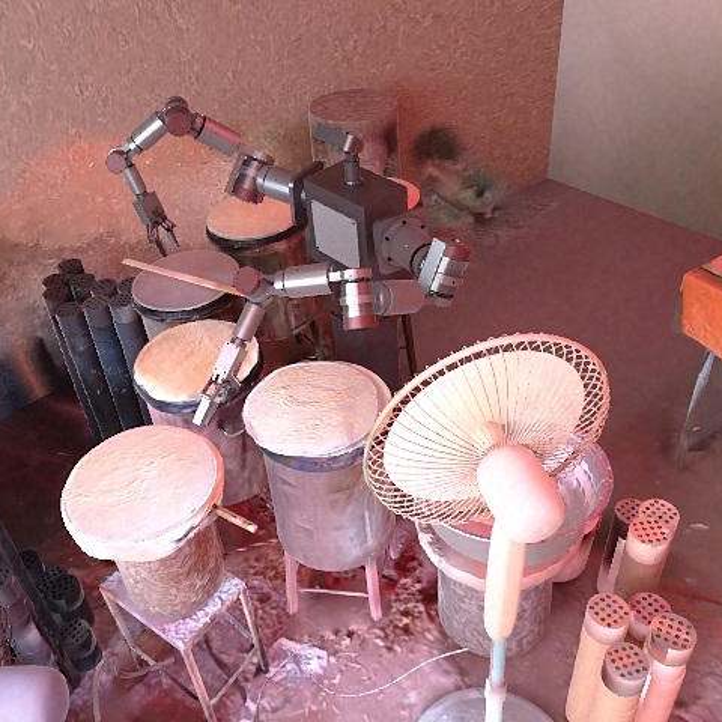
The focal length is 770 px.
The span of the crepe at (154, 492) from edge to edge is 0.38 m.
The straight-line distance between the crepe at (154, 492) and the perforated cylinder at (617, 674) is 1.18 m.
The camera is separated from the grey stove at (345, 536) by 2.22 m.
